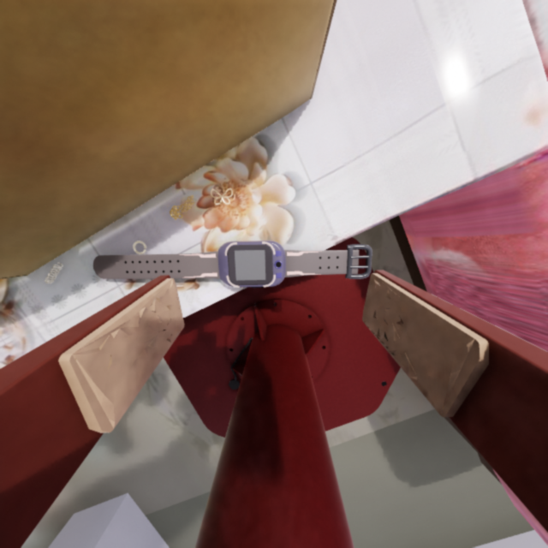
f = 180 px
(1) Which of the surface at (238, 38) or the surface at (257, 498) is the shorter distance from the camera?
Solution: The surface at (238, 38).
(2) Please tell me the depth of the surface at (321, 320) as seen from the camera. Report lengths in mm.
Solution: 436 millimeters.
(3) how far away is the surface at (309, 381) from the camera in this shot
Report lengths in mm.
Solution: 284 millimeters.
(4) How far does the camera sit from the surface at (71, 135)? Report lengths in mm.
Solution: 79 millimeters.
(5) How much distance separates the camera from the surface at (68, 233)? Report lengths in mm.
Solution: 148 millimeters.
(6) i need the depth for the surface at (247, 520)
Report lengths in mm.
Solution: 126 millimeters.
